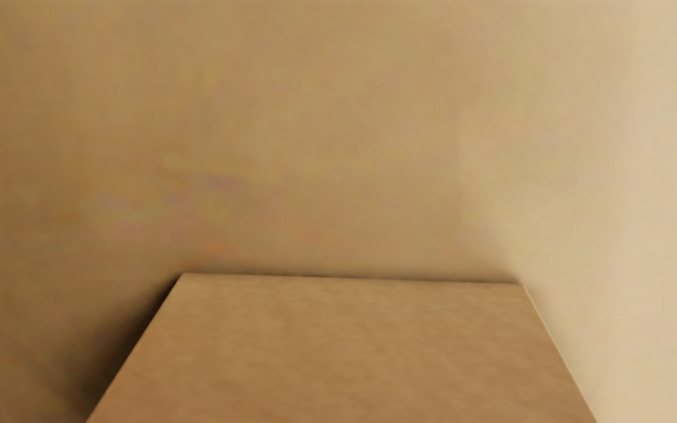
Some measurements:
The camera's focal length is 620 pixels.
Find the distance between the spot at <172, 278> and the camera.
1. 6.4 inches
2. 2.9 inches
3. 4.3 inches
3
How far from the spot at <30, 129> is the spot at <530, 4>?
1. 3.2 inches
2. 5.6 inches
1
Camera-to-spot at <305, 149> range?
1. 2.7 inches
2. 4.0 inches
3. 6.0 inches
2
At what distance from the camera does the spot at <530, 4> appear?
1. 2.1 inches
2. 3.6 inches
2
Give me the depth of the spot at <356, 51>.
1. 3.8 inches
2. 2.5 inches
1
